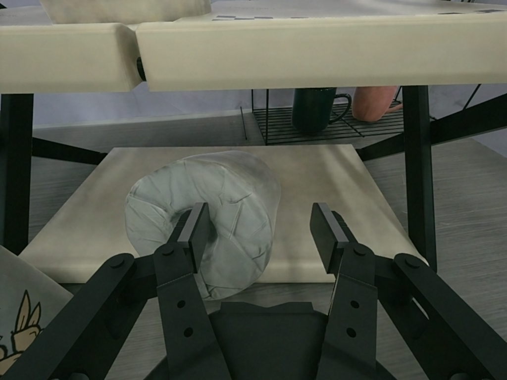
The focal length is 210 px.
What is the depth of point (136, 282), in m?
0.083
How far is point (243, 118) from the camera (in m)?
0.540
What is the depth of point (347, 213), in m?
0.276
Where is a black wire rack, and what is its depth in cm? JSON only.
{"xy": [266, 122], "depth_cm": 38.9}
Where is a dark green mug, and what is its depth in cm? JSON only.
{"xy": [306, 101], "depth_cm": 41.4}
